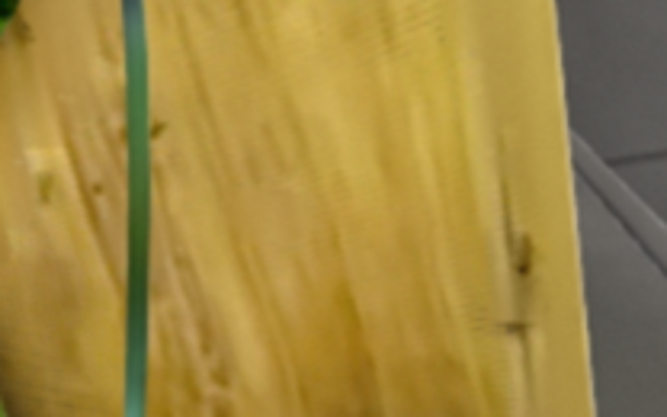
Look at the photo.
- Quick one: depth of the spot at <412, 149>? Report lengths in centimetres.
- around 15.8 cm
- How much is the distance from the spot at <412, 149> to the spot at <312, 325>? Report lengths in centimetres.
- around 4.0 cm
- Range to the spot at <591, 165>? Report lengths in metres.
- around 0.800 m
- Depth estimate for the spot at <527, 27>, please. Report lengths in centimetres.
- around 15.1 cm
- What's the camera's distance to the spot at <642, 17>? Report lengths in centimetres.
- around 103.8 cm
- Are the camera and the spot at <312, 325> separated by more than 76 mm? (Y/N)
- Y
